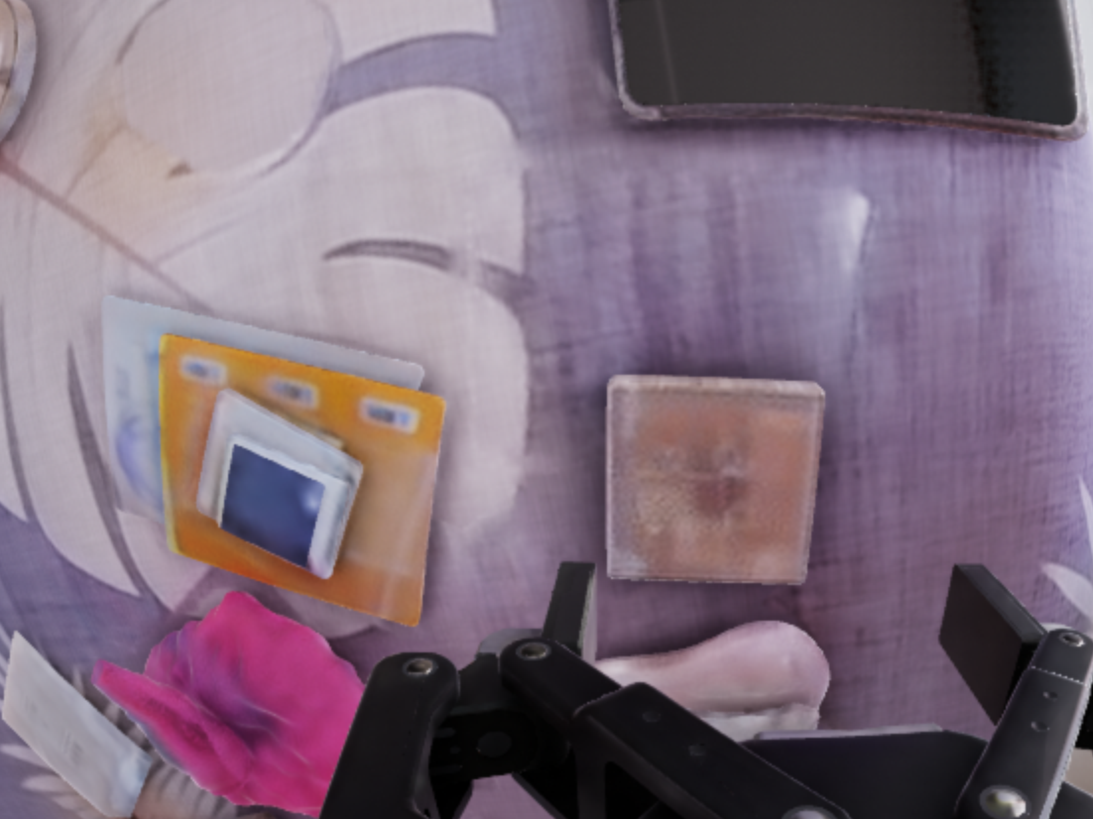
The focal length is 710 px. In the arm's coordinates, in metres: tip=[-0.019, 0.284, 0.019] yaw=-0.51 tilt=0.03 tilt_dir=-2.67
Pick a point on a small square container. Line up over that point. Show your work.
Small square container: at (687, 467)
Where the gripper would land: (746, 499)
Offset right in the picture ≈ -0.020 m
Offset up in the picture ≈ 0.011 m
Picture right, in the arm's axes = (cos(yaw), sin(yaw)) = (cos(-0.51), sin(-0.51)) = (0.873, -0.488)
Picture up, in the arm's axes = (-sin(yaw), cos(yaw)) = (0.488, 0.873)
Move = offset right · picture right + offset up · picture up = -0.020 · (0.873, -0.488) + 0.011 · (0.488, 0.873) = (-0.012, 0.019) m
New position = tip + move = (-0.019, 0.284) + (-0.012, 0.019) = (-0.031, 0.303) m
Distance to move = √((-0.012)² + 0.019²) = 0.022 m
Lined up before the move (within 0.02 m)? 0.022 ≥ 0.02, so no
